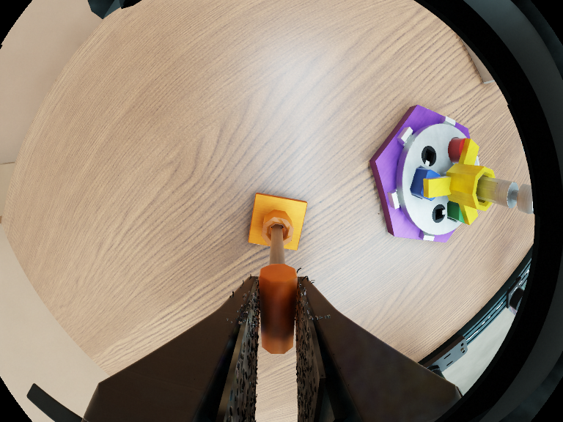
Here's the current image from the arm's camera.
Looking at the spot at (237, 73) and the yellow three-armed collar at (465, 175), what sits nearer the lens is the yellow three-armed collar at (465, 175).
Looking at the spot at (513, 245) and the spot at (506, 120), what sits nearer the lens is the spot at (506, 120).
Relative to the camera, the stand at (277, 206) sits at a depth of 21.0 centimeters.
Measured point to point, the yellow three-armed collar at (465, 175) and the spot at (513, 245) are 30.3 centimeters apart.
The spot at (333, 213) lies at roughly 22.2 centimeters from the camera.
The distance between the lens and the spot at (299, 167) is 21.1 centimeters.
The spot at (128, 157) is at a depth of 20.2 centimeters.
